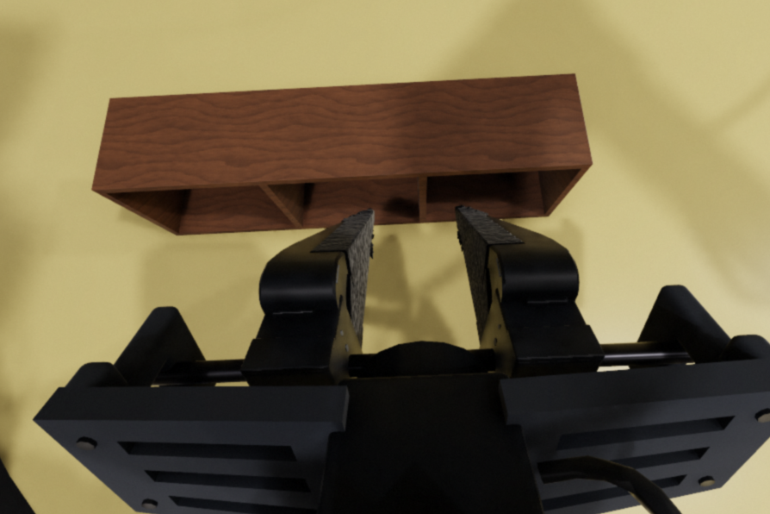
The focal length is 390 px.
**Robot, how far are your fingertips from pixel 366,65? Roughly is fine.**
16 cm

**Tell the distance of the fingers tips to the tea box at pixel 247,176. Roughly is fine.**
8 cm

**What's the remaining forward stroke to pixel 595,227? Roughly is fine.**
5 cm

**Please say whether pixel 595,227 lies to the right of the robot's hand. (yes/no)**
yes

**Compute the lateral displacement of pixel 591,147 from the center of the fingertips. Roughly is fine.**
right: 12 cm

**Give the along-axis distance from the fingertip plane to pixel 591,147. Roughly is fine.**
9 cm

